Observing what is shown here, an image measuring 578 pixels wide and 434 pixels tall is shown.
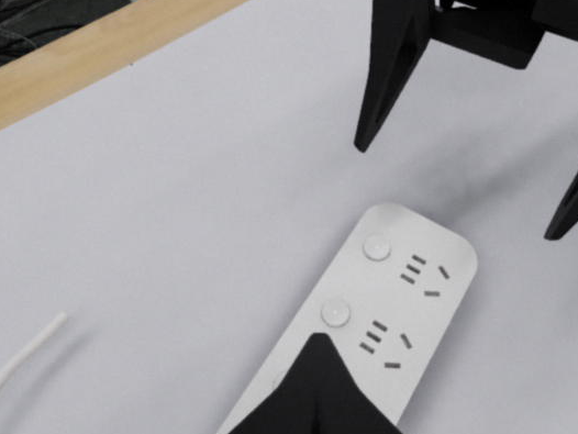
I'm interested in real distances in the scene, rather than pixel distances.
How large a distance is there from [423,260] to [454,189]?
0.075 metres

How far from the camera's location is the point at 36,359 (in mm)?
243

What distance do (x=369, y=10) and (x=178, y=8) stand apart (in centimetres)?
18.5

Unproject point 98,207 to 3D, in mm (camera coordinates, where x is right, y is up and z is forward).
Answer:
(-128, 6, 288)

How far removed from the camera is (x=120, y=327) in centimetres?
24.6

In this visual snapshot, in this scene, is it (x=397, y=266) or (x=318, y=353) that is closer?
(x=318, y=353)

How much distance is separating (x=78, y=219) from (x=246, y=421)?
0.856 feet

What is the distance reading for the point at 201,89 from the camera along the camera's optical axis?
330mm

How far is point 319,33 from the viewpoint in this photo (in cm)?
34.6

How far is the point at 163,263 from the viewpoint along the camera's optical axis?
26.3cm

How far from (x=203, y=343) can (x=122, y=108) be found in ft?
0.647

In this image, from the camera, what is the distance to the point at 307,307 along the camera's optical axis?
210 millimetres

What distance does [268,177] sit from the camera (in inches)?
11.22

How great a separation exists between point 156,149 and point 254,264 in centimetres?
11.8

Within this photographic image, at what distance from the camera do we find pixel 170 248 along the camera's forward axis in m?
0.267

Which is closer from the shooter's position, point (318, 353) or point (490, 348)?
point (318, 353)

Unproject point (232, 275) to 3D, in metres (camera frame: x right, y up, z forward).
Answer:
(-0.034, -0.037, 0.254)

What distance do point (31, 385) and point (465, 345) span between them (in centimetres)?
24.3

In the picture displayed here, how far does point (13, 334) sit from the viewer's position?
0.252m

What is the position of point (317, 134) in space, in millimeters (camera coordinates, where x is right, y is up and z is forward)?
(21, 58, 298)
